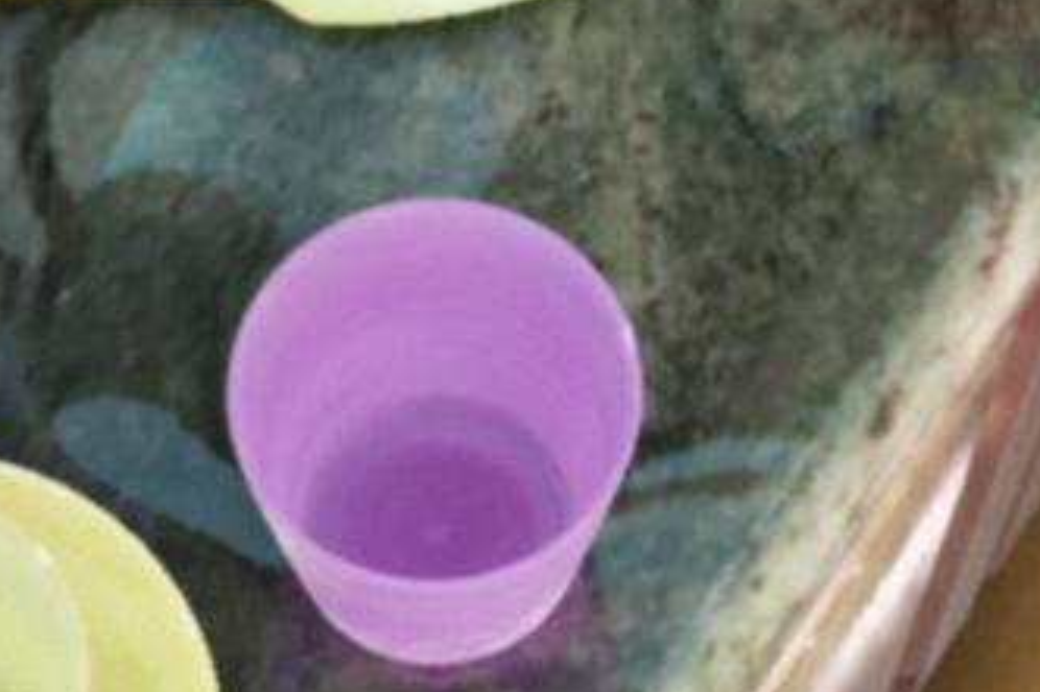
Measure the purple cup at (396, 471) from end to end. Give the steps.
Real size ~ 8.6 cm
Edges: (326, 613), (524, 216)
Apparent size = sqrt((524 - 326)**2 + (613 - 216)**2) = 444 px
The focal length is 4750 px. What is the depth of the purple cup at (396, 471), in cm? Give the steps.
Depth = focal length * real size / apparent size = 4750 * 8.6 / 444 = 92.0 cm
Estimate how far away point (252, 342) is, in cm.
88.4
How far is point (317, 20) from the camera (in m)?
0.99
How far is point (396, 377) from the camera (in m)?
0.94
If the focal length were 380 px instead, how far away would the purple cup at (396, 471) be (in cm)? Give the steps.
Depth = focal length * real size / apparent size = 380 * 8.6 / 444 = 7.4 cm
